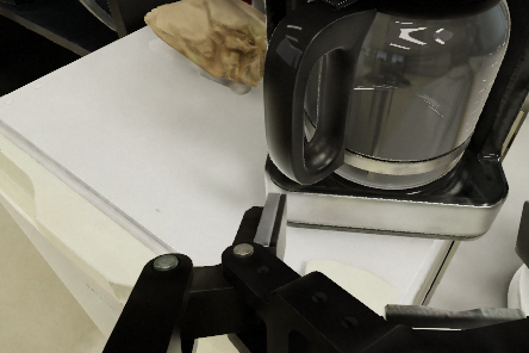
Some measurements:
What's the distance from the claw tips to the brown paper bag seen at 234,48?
Around 360 mm.

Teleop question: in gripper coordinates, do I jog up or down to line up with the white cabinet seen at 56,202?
Down.

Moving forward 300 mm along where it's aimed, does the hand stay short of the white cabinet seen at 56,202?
Nope.

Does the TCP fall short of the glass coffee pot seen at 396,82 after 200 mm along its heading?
Nope.

